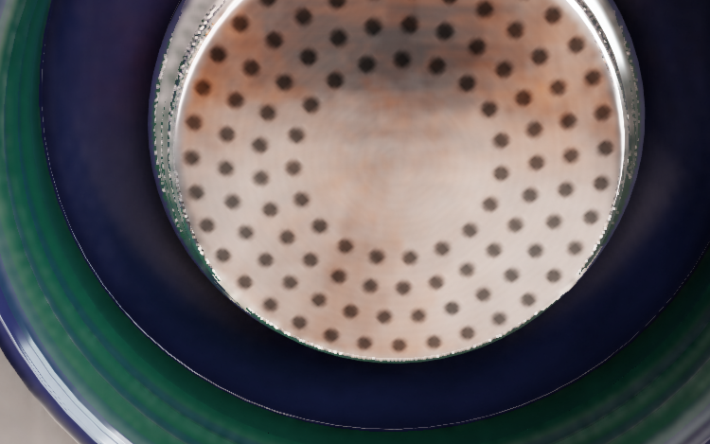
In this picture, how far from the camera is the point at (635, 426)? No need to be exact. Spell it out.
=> Nine centimetres.
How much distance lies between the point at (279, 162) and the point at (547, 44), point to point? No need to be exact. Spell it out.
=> Two centimetres.
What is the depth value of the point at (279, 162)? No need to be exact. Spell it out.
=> Nine centimetres.
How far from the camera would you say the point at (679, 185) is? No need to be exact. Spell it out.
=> Ten centimetres.
